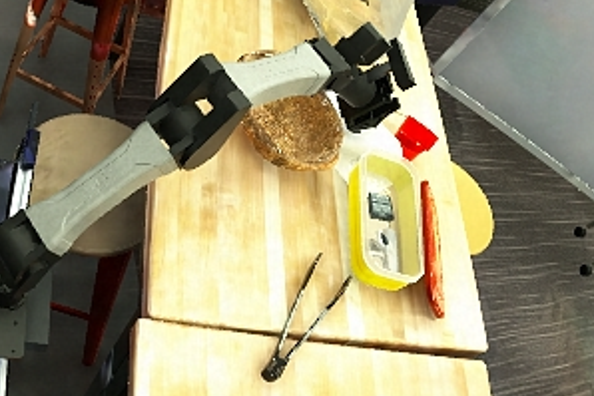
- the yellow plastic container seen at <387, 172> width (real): 5.0 in
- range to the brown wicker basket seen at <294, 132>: 42.5 in
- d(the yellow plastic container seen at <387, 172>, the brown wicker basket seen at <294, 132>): 7.4 in
